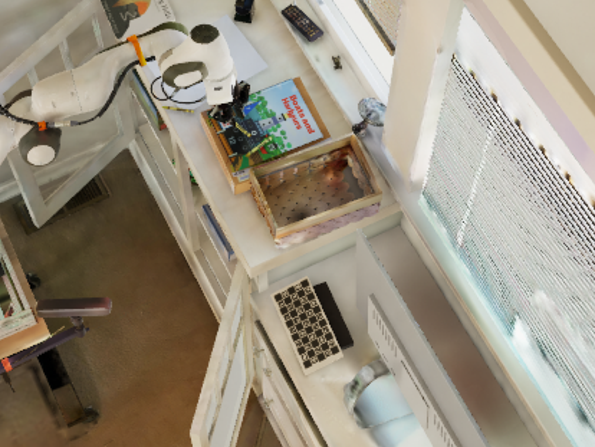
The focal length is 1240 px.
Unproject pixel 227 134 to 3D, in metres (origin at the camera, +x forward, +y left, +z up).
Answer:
(3.313, 0.187, 0.239)

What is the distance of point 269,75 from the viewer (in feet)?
11.405

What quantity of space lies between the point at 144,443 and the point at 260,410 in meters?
0.405

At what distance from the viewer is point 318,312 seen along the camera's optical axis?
10.937 feet

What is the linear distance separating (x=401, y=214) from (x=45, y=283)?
4.979 ft

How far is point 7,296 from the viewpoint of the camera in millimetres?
3463

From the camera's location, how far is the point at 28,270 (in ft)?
14.377

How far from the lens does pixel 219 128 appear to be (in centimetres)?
332.0

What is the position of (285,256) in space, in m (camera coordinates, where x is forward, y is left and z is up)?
(3.244, 0.032, -0.086)

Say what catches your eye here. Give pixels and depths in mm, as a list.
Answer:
- glass cabinet door (219, 406): 3405 mm
- book (276, 101): 3361 mm
- brown wooden crate (344, 193): 3293 mm

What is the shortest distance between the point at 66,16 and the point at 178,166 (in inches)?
22.15

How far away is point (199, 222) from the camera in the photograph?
435.7 cm

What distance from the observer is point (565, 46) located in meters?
2.194

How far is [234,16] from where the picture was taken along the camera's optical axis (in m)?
3.561

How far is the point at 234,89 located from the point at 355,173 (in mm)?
403

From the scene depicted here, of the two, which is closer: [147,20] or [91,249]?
[147,20]
